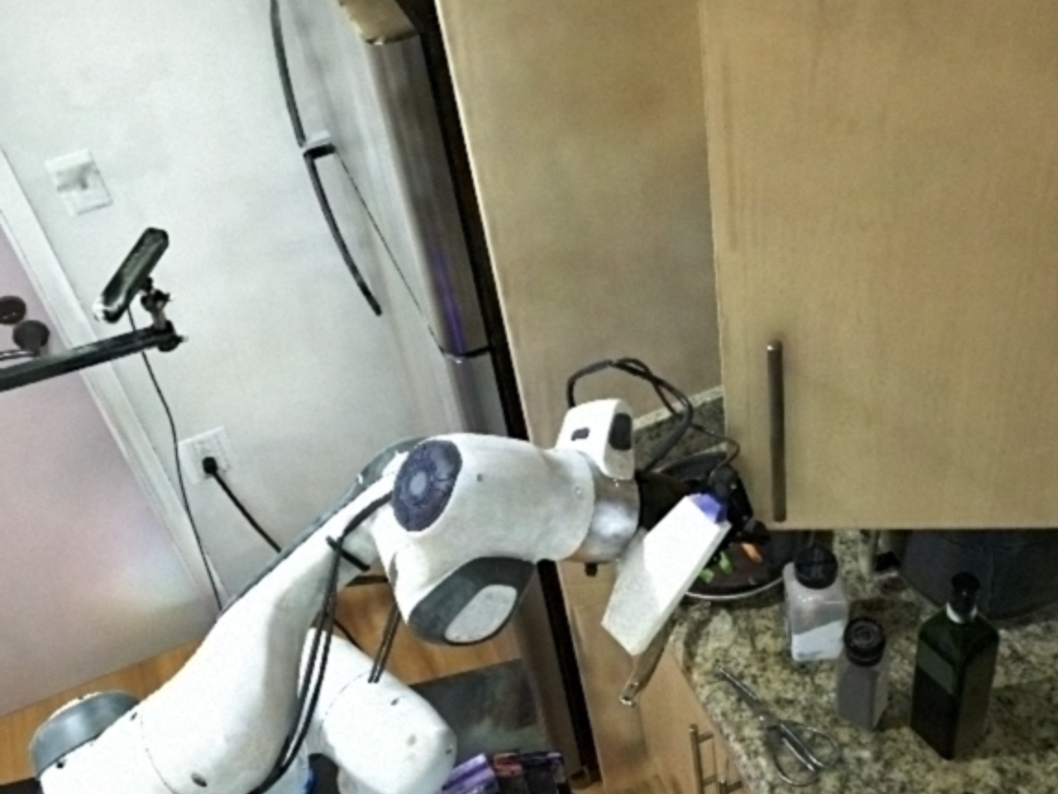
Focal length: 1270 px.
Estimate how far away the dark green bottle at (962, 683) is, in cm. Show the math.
True size ≈ 9.4 cm
Opposite edges: (913, 677), (993, 688)
Apparent size = √((993 − 913)² + (688 − 677)²) = 81 px
Depth = focal length × true size ÷ apparent size = 1270 × 9.4 ÷ 81 = 147.4 cm
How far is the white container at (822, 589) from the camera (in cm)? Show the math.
True size ≈ 8.4 cm
Opposite edges: (784, 604), (848, 602)
Apparent size = √((848 − 784)² + (604 − 602)²) = 64 px
Depth = focal length × true size ÷ apparent size = 1270 × 8.4 ÷ 64 = 166.7 cm
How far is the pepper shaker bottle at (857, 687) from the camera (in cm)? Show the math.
True size ≈ 6.6 cm
Opposite edges: (836, 687), (887, 689)
Apparent size = √((887 − 836)² + (689 − 687)²) = 51 px
Depth = focal length × true size ÷ apparent size = 1270 × 6.6 ÷ 51 = 164.4 cm
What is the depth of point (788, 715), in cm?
167.3
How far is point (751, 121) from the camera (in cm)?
86.4
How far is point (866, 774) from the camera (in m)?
1.60
